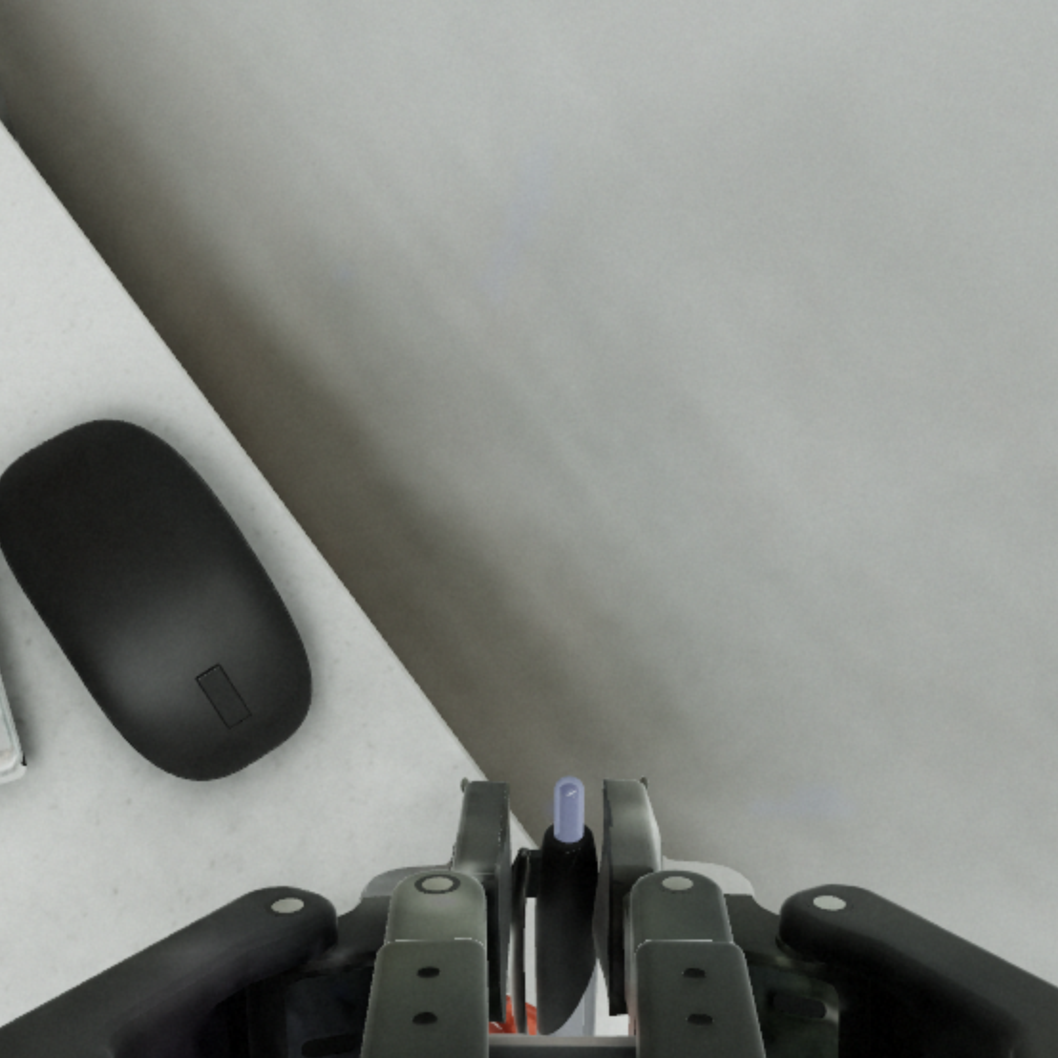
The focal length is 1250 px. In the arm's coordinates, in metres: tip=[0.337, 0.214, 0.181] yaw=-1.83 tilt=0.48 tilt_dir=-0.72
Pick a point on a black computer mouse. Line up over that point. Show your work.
Black computer mouse: pixel (172, 688)
Spot straight below the gripper: (408, 854)
Gap right in the image ≈ -0.073 m
Gap up in the image ≈ 0.048 m
Image right, in the arm's axes = (cos(yaw), sin(yaw)) = (cos(-1.83), sin(-1.83)) = (-0.256, -0.967)
Image up, in the arm's axes = (-sin(yaw), cos(yaw)) = (0.967, -0.256)
Move = gap right · image right + gap up · image up = -0.073 · (-0.256, -0.967) + 0.048 · (0.967, -0.256) = (0.065, 0.058) m
New position = tip + move = (0.337, 0.214) + (0.065, 0.058) = (0.402, 0.272) m
Length of the move = √(0.065² + 0.058²) = 0.087 m
Lined up to begin with (within 0.02 m)? 0.087 ≥ 0.02, so no
